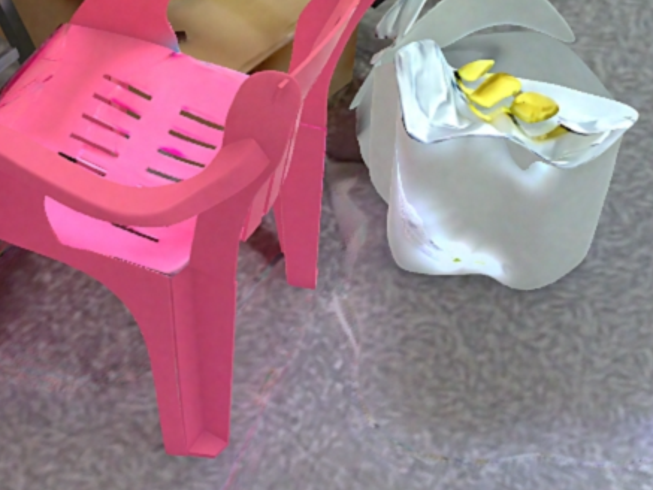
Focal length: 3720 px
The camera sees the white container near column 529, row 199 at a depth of 4.7 metres.
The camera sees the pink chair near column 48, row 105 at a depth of 4.6 metres.
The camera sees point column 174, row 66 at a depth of 4.7 metres.
